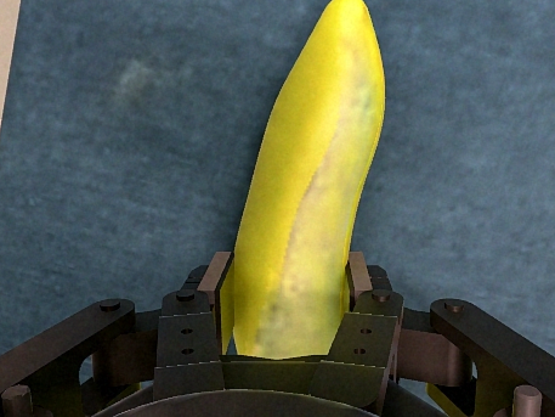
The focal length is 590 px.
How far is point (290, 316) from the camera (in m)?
0.18
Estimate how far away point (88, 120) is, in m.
0.21
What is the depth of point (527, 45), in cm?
20.2
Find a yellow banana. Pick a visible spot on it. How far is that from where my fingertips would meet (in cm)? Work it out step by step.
Where the fingertips would meet: at (289, 285), depth ≈ 19.6 cm
Yellow banana: at (281, 304), depth ≈ 17.7 cm
Forward = object depth − fingertip depth = 17.7 − 19.6 = -1.9 cm
Right of the fingertips ≈ -0.2 cm
Down from the fingertips ≈ 0.3 cm
Distance = √(forward² + right² + down²) = √((-1.9)² + (-0.2)² + 0.3²) = 1.9 cm
